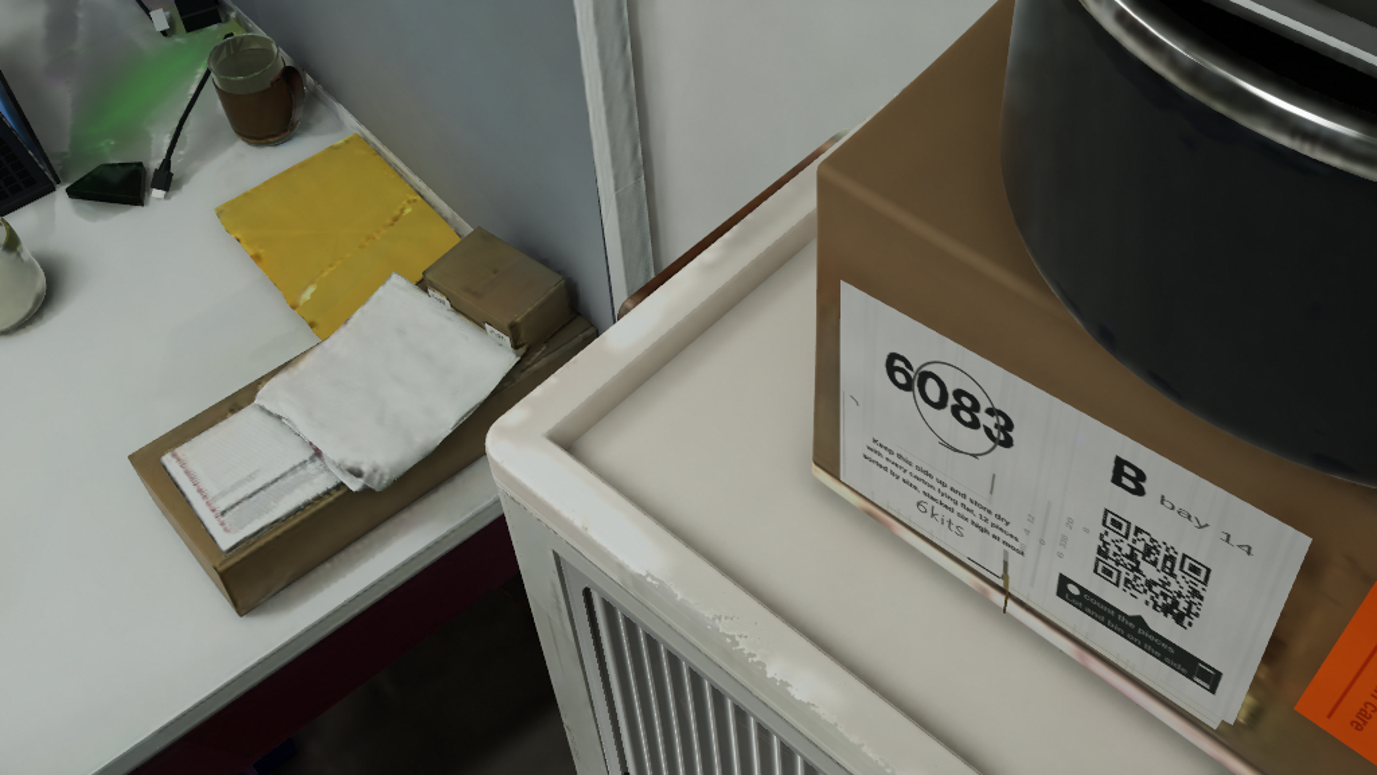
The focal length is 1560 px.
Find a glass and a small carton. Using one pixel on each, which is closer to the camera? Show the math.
Glass: at (252, 89), depth ~ 185.4 cm
Small carton: at (530, 315), depth ~ 155.6 cm
Comparison: 155.6 < 185.4
Closer: small carton
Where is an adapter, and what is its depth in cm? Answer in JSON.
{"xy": [129, 187], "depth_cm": 187.2}
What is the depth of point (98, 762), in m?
1.41
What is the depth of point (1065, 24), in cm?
34.9
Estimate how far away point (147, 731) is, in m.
1.43
